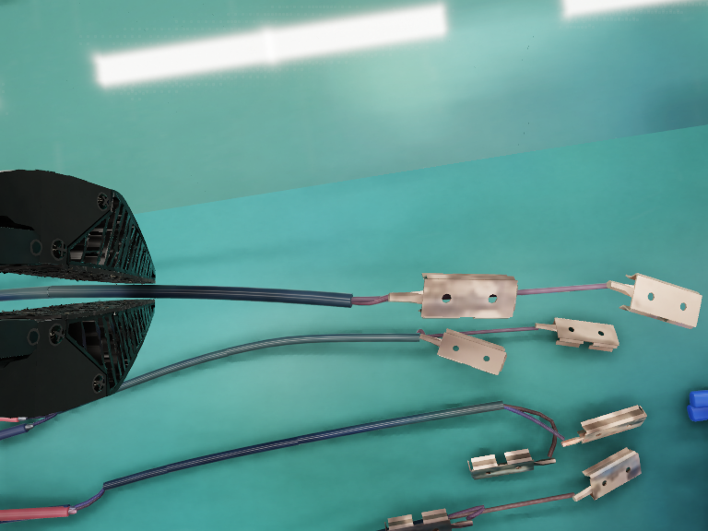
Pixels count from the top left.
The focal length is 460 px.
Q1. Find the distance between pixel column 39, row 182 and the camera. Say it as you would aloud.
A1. one hundred twelve millimetres

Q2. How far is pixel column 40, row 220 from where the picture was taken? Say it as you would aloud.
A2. one hundred twelve millimetres

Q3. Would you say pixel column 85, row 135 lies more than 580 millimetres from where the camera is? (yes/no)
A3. no

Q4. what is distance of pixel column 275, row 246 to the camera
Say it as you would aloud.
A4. three hundred three millimetres

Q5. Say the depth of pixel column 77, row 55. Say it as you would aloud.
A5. three hundred eighteen millimetres

